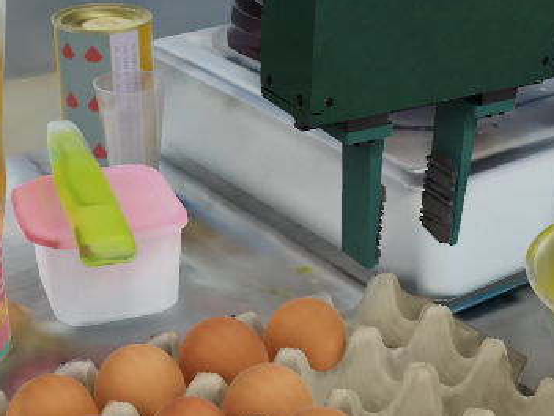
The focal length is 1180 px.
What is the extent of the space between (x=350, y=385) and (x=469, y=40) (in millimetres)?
203

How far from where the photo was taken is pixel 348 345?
63.7 cm

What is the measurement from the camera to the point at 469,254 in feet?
2.37

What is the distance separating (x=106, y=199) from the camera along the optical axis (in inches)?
27.88

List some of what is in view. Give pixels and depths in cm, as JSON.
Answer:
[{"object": "green plastic utensil", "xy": [98, 232], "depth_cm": 66.8}]

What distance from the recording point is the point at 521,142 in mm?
739

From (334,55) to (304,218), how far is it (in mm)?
307

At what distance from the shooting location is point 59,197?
29.42 inches

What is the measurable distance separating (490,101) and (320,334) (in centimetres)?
15.4

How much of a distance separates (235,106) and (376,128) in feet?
1.02

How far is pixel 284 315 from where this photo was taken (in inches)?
25.12

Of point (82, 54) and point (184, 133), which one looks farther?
point (184, 133)

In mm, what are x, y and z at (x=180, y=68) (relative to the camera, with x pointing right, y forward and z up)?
(-73, 900, 105)

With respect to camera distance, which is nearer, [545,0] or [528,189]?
[545,0]

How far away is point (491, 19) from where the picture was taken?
21.86 inches

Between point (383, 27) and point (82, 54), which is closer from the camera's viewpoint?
point (383, 27)

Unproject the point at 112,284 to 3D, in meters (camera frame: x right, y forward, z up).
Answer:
(-0.099, 0.719, -0.046)

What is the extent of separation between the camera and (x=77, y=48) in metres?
0.84
